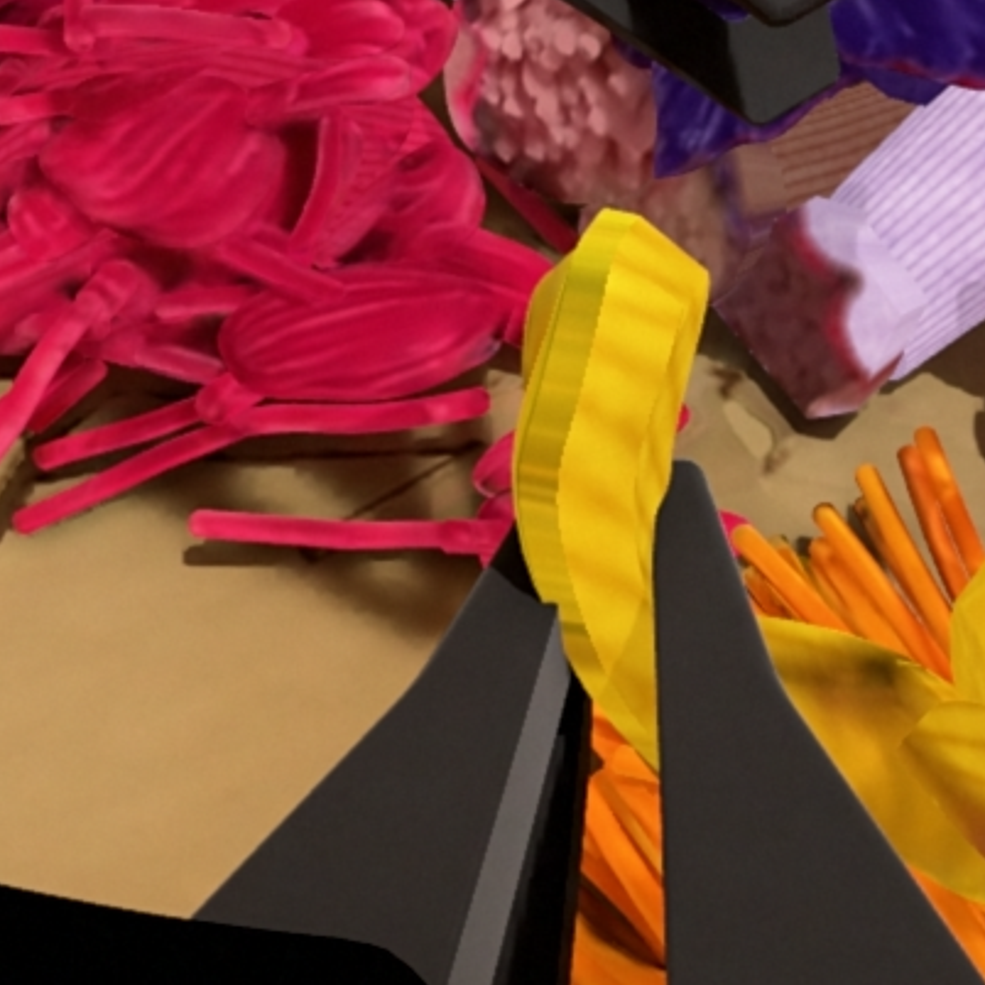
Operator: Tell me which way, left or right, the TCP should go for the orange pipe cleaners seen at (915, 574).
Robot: right
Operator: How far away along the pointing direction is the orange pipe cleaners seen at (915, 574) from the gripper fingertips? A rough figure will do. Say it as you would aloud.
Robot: five inches
